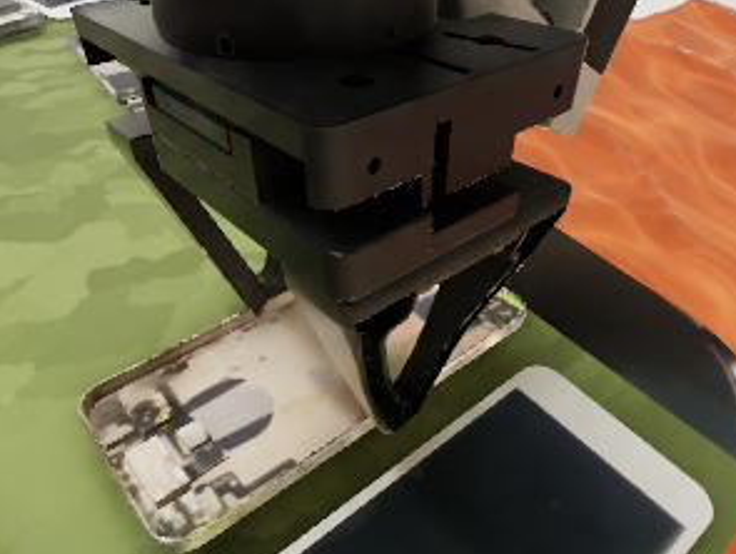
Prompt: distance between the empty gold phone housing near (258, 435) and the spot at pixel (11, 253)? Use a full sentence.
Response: The direct distance between the empty gold phone housing near (258, 435) and the spot at pixel (11, 253) works out to 140 millimeters.

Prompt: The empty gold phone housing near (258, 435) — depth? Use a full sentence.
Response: Measured from the camera, the empty gold phone housing near (258, 435) is 155 millimeters away.

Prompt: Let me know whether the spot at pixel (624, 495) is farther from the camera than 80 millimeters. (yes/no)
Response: Yes.

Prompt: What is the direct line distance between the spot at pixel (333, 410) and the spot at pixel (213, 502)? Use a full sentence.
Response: From the spot at pixel (333, 410) to the spot at pixel (213, 502) it is 43 millimeters.

